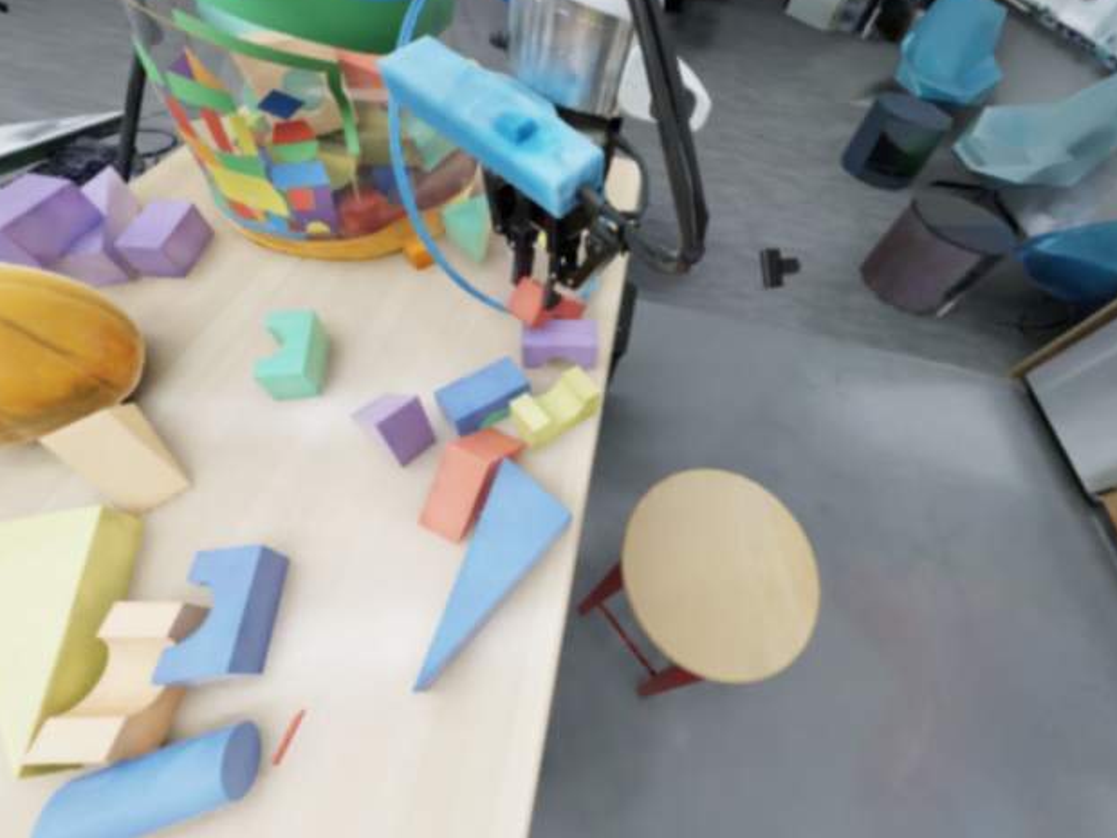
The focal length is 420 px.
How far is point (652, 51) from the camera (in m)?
0.10
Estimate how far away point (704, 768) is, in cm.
108.0
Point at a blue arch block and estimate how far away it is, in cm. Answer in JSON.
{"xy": [244, 651], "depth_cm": 26.0}
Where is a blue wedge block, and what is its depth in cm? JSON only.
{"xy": [518, 522], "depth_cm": 31.7}
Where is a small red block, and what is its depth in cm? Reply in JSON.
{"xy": [535, 318], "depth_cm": 40.2}
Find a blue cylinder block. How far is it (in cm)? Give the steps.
Pixel: (192, 791)
Edge pixels: (130, 758), (158, 831)
Apparent size = √((158 - 130)² + (831 - 758)²) = 78 px
Actual size ≈ 4.0 cm
Distance from the camera = focal length · actual size / apparent size = 420 · 4.0 / 78 = 21.5 cm
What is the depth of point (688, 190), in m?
0.12
